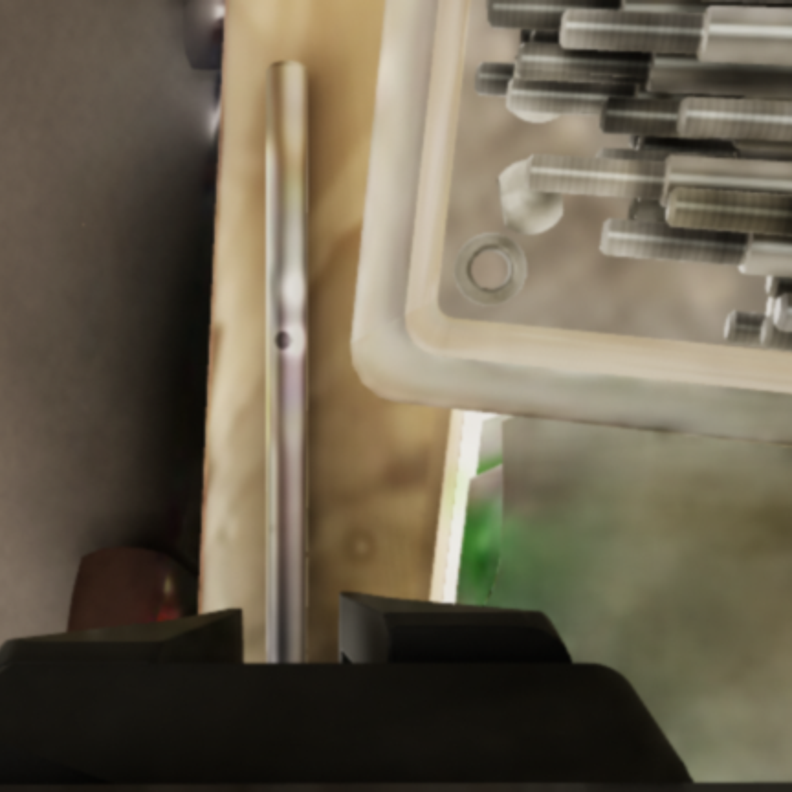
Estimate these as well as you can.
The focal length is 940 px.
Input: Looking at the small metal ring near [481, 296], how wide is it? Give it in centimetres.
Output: 1.3
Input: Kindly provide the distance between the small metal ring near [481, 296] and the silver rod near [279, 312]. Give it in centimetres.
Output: 3.8
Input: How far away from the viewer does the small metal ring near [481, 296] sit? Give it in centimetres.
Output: 17.0
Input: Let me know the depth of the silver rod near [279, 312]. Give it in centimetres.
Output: 17.7
